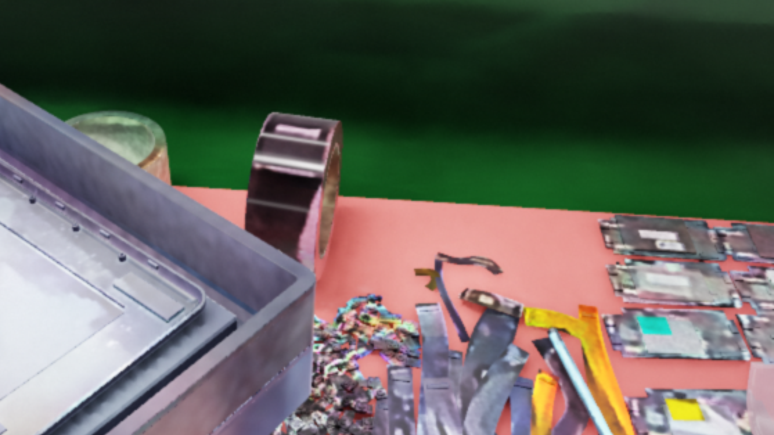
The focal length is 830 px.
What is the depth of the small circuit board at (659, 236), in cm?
65.4
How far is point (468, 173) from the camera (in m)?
0.718
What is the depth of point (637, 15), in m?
0.960
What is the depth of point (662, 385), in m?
0.547
